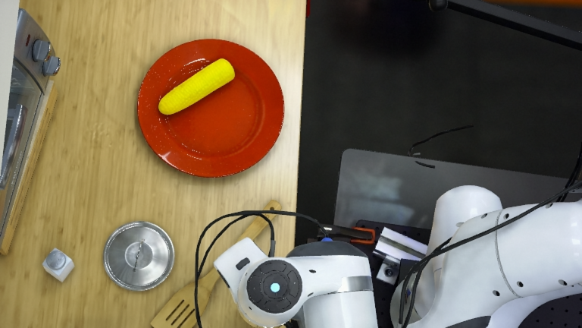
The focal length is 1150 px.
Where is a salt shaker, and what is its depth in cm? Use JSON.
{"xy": [55, 265], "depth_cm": 186.8}
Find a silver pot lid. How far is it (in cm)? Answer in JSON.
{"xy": [151, 255], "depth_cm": 194.4}
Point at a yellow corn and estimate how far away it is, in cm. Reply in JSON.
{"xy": [222, 71], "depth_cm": 201.4}
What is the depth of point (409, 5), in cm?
303.3
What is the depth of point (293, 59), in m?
2.079
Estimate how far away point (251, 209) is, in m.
1.991
